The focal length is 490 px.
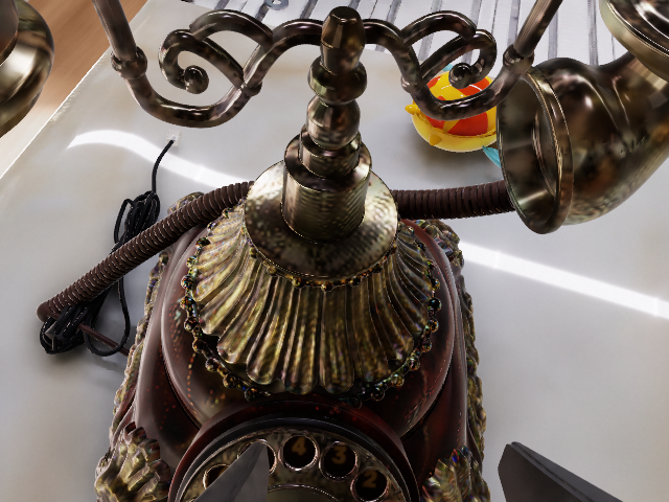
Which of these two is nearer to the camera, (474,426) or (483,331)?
(474,426)

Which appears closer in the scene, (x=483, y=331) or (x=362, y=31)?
(x=362, y=31)

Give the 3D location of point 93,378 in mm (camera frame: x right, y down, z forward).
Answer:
(-135, 71, 273)

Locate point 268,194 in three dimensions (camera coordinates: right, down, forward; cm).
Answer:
(-2.2, -1.9, 15.9)

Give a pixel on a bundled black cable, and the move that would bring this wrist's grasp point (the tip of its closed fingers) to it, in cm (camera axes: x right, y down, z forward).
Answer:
(64, 331), offset (-16.1, -0.4, 15.3)

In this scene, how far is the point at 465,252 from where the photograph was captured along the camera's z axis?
1.109ft

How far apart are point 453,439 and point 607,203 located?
12.4 cm

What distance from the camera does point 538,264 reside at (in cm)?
33.8

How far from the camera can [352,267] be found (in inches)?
5.83

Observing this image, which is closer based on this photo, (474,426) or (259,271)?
(259,271)

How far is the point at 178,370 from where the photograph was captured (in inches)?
7.51

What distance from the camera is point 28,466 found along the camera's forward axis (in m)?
0.25

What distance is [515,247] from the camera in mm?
344

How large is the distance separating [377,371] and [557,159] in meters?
0.09

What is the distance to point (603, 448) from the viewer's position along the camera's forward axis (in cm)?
27.5

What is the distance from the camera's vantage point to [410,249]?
0.638ft

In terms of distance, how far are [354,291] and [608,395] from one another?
220 mm

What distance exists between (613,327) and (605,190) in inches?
8.93
